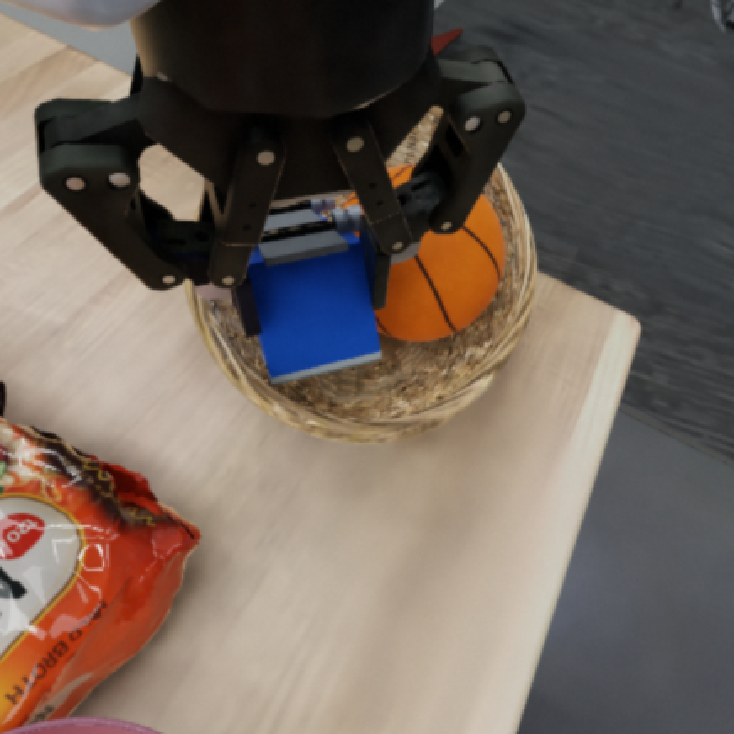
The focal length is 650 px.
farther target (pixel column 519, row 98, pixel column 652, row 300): pixel column 652, row 300
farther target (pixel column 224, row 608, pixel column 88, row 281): pixel column 88, row 281
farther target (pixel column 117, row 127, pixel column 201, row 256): pixel column 201, row 256
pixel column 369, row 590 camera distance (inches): 11.3
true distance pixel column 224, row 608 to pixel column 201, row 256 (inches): 5.8
